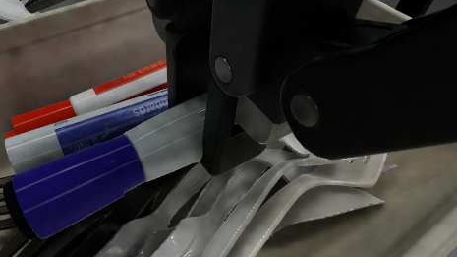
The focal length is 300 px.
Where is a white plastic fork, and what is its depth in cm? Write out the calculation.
Position in the image: (189, 233)
Edge pixels: (174, 229), (202, 253)
Apparent size = √((202 − 174)² + (253 − 229)²) = 37 px
True size ≈ 1.1 cm
Distance = focal length × true size ÷ apparent size = 300 × 1.1 ÷ 37 = 8.9 cm
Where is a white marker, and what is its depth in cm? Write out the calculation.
Position in the image: (169, 150)
Edge pixels: (164, 111), (189, 164)
Apparent size = √((189 − 164)² + (164 − 111)²) = 59 px
True size ≈ 1.7 cm
Distance = focal length × true size ÷ apparent size = 300 × 1.7 ÷ 59 = 8.6 cm
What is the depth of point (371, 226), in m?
0.102
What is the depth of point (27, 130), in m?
0.119
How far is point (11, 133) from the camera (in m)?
0.122
